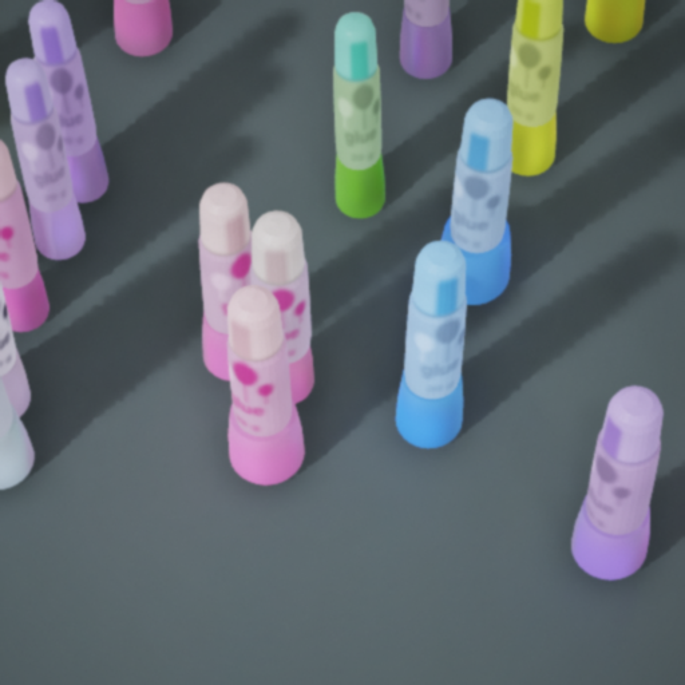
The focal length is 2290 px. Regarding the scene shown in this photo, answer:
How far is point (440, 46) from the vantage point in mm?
694

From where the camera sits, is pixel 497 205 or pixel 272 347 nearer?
pixel 272 347

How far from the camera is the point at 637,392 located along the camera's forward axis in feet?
1.798

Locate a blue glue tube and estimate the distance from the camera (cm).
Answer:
(476,226), 62.7 cm

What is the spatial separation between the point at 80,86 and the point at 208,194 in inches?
3.07

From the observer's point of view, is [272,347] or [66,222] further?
[66,222]

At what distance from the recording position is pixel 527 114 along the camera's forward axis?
66.0 cm

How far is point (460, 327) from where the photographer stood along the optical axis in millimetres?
590

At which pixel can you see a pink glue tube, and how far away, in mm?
[274,412], 596 mm

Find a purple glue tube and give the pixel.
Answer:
(609, 498)

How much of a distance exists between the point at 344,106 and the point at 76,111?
3.02 inches

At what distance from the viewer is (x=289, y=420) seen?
607 mm

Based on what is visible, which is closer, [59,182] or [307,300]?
[307,300]

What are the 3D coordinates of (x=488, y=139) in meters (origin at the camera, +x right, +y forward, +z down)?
(0.038, 0.598, -0.053)

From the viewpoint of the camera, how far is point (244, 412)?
1.959 ft

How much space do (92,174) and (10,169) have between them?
0.070 meters

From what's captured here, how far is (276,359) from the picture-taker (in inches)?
22.77

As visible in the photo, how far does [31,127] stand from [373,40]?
9.6 centimetres

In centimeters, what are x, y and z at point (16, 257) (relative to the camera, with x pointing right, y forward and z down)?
(-8.9, 62.6, -2.3)

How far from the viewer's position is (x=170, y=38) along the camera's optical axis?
713 millimetres
